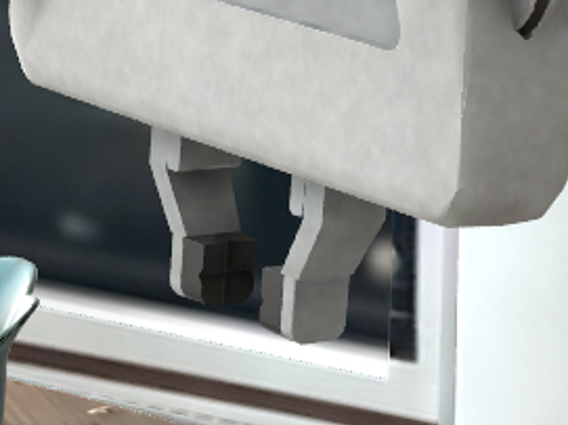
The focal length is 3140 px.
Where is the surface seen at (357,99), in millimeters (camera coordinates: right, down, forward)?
(18, -28, 766)

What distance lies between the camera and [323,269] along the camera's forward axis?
80.8cm

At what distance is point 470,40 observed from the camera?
73.4 centimetres

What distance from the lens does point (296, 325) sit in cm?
81.1

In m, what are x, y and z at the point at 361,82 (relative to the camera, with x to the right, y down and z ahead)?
(0.019, -0.032, 0.765)

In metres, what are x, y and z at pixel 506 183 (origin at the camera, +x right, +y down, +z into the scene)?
(0.053, -0.007, 0.744)

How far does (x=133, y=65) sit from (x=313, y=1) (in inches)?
3.06

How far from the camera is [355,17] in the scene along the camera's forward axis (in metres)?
0.769

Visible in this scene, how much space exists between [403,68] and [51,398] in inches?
19.46

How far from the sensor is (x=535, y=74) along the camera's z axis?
2.445 feet

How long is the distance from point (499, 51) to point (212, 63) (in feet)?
0.336

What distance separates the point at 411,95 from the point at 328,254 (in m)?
0.070

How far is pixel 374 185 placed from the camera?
2.506 feet

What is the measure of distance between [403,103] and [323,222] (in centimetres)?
5.4

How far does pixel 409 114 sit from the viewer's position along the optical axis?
75.1 centimetres

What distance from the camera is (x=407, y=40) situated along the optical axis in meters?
0.749

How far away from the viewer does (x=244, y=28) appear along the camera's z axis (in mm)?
802
